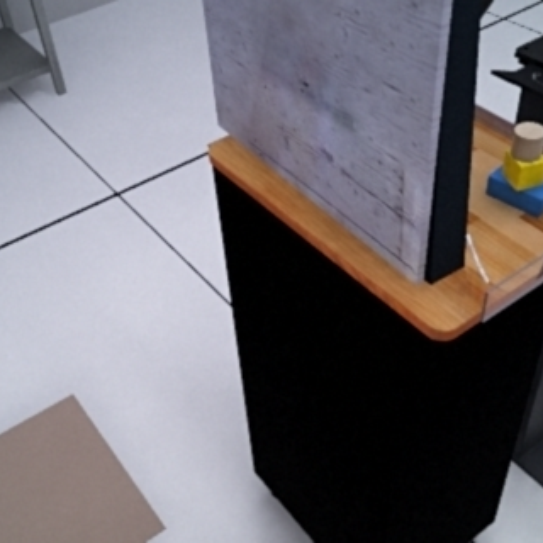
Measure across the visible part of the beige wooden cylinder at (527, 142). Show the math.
Real size ~ 4.2 cm
Edge pixels: (524, 162), (532, 122)
Size in pixels = sqrt((532 - 524)**2 + (162 - 122)**2) = 41 px
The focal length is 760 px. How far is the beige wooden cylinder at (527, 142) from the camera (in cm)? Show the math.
Distance = focal length * real size / size in pixels = 760 * 4.2 / 41 = 77.9 cm
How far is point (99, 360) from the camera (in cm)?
169.5
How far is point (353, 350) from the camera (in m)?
0.844
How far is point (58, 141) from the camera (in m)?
2.379
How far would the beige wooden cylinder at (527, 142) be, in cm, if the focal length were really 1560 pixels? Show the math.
Distance = focal length * real size / size in pixels = 1560 * 4.2 / 41 = 159.8 cm
